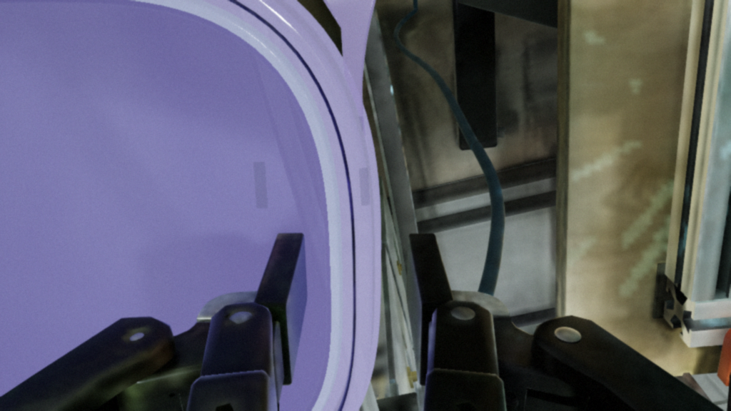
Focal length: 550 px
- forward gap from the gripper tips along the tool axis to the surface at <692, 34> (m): 0.192
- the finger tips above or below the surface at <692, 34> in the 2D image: below
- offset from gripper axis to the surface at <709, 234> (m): right by 0.208, down by 0.067
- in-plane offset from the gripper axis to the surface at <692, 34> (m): right by 0.189, up by 0.045
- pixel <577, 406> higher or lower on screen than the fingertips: lower
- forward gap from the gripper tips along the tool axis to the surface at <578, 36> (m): 0.199
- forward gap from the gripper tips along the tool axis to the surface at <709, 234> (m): 0.162
